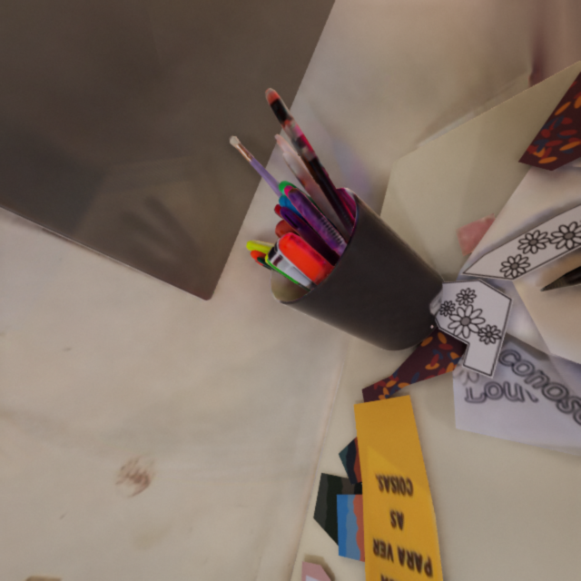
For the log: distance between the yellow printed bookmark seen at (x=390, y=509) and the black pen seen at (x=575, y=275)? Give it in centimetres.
17.0cm.
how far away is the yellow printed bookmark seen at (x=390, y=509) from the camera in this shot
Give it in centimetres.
19.4cm.
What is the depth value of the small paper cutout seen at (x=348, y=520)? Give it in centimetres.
21.4cm.
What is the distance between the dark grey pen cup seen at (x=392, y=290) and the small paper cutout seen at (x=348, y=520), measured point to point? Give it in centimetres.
16.2cm.
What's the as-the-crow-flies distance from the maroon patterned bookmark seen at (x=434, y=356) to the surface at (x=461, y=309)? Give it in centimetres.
3.7cm.
